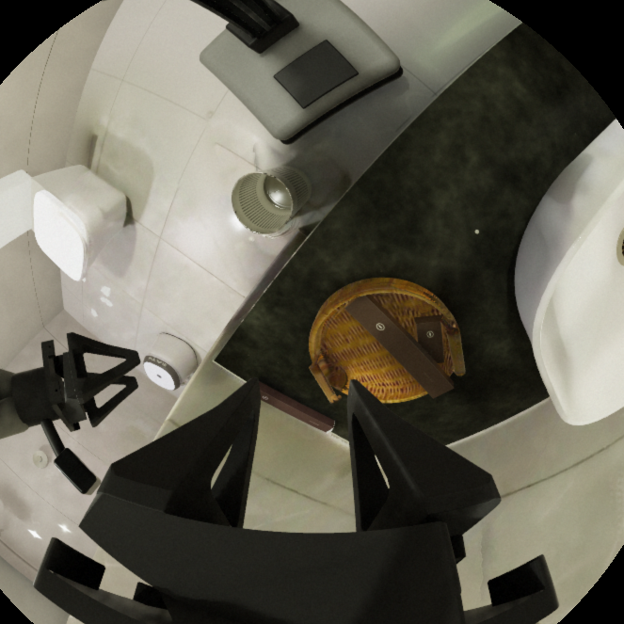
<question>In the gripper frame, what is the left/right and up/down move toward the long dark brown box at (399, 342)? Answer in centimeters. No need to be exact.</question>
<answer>12 cm to the right, 9 cm down.</answer>
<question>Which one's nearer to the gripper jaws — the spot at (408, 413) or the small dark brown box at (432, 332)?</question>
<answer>The small dark brown box at (432, 332).</answer>
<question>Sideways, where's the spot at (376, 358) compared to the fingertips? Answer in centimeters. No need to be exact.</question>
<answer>11 cm to the right.</answer>
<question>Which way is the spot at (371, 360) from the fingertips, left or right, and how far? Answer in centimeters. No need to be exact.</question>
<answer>10 cm to the right.</answer>
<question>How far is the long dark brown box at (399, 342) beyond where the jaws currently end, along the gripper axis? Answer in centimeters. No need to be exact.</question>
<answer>19 cm.</answer>
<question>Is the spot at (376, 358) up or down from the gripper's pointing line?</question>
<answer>Down.</answer>
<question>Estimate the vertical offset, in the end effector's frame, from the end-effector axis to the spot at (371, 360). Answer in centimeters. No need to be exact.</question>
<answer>15 cm down.</answer>
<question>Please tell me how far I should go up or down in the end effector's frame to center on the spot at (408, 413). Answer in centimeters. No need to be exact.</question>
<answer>28 cm down.</answer>
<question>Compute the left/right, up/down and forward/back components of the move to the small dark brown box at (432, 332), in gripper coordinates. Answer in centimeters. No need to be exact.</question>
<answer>17 cm to the right, 8 cm down, 20 cm forward.</answer>
